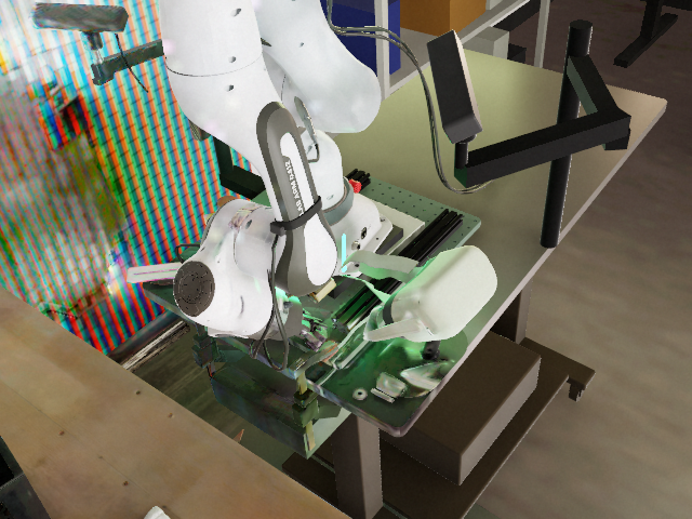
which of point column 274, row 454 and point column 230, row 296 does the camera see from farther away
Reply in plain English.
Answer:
My answer is point column 274, row 454.
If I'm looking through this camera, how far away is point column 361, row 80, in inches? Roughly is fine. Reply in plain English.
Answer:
The camera is 42 in from point column 361, row 80.
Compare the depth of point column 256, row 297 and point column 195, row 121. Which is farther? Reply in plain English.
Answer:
Point column 256, row 297 is more distant.
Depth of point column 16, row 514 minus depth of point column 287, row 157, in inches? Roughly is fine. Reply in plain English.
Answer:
5 in, approximately.
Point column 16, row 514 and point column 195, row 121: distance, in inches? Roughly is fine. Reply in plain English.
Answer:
My estimate is 23 in.
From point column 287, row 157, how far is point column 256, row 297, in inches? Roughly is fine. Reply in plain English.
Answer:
About 9 in apart.
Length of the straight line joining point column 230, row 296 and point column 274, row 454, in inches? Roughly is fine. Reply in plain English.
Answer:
approx 52 in
